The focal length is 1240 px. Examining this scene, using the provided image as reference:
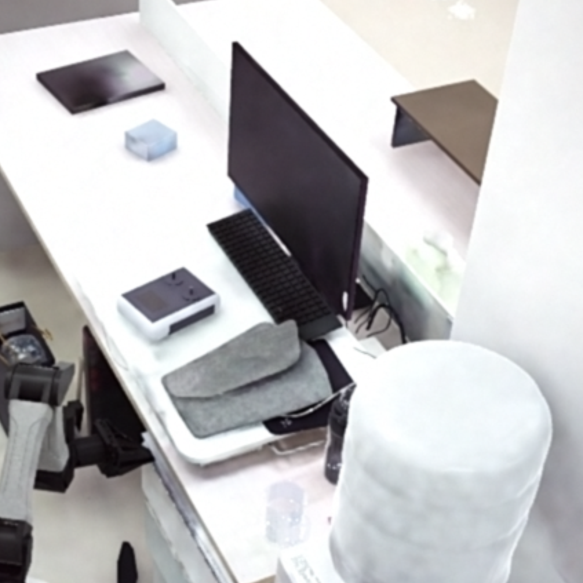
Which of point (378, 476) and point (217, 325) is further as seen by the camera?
point (217, 325)

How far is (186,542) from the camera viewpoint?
2.282 meters

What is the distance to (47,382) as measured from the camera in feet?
6.638

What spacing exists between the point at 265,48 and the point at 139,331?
1.361 m

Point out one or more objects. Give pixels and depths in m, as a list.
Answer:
- black monitor (302, 214): 2.488 m
- white platform (146, 365): 2.411 m
- keyboard (272, 283): 2.602 m

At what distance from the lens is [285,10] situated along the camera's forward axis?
12.357 feet

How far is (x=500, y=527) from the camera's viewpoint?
1596 mm

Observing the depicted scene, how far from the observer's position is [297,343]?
2.393 m

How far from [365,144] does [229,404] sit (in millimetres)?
1110

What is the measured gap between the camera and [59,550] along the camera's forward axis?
3050mm

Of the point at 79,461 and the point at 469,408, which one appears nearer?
the point at 469,408

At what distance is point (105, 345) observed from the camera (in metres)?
2.539

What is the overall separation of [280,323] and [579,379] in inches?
39.14

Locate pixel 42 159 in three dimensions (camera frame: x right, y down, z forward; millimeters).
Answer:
(-613, -325, 3055)

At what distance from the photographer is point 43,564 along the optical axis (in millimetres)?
3013

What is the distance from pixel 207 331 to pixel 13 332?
3.400 ft

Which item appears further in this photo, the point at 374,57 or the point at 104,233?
the point at 374,57

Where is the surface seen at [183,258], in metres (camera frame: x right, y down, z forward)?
(-0.232, -0.071, 2.686)
